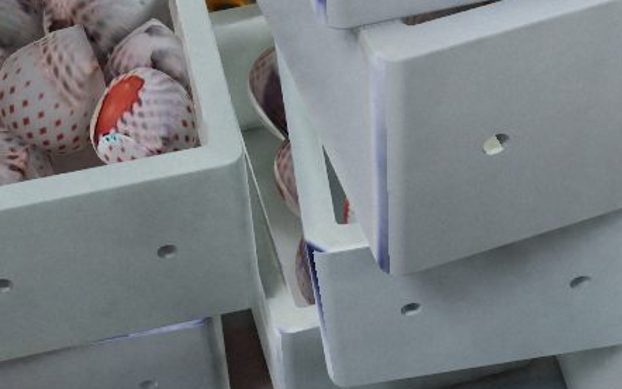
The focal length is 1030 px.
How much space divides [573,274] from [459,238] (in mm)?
117

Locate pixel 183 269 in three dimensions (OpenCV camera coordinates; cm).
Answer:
(-8.3, 4.9, 66.7)

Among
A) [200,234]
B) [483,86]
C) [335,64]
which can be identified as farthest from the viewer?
[200,234]

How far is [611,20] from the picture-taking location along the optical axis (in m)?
0.452

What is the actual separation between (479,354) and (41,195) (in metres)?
0.300

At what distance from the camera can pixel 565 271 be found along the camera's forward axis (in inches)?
24.26

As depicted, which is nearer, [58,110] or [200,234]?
[200,234]

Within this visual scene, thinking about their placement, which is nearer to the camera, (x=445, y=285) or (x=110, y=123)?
(x=445, y=285)

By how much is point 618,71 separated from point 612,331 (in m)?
0.255

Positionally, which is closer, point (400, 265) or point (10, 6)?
point (400, 265)

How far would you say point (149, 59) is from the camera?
71.9 cm

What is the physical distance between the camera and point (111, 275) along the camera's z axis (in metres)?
0.653

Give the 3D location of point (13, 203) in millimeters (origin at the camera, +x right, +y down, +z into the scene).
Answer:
(-170, 5, 584)

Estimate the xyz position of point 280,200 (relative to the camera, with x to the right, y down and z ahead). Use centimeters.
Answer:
(-2.8, 0.6, 96.2)

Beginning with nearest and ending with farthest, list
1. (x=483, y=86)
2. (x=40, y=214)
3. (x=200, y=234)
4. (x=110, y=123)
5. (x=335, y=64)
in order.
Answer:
(x=483, y=86) < (x=335, y=64) < (x=40, y=214) < (x=200, y=234) < (x=110, y=123)

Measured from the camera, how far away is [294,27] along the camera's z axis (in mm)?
590

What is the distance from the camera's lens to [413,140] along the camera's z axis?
468mm

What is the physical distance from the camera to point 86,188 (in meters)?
0.590

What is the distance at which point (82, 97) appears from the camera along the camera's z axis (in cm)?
70.4

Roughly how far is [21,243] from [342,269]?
19.2 cm

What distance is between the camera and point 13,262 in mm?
621

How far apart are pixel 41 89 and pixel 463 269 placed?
1.009 ft

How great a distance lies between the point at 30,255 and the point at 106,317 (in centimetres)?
8.8
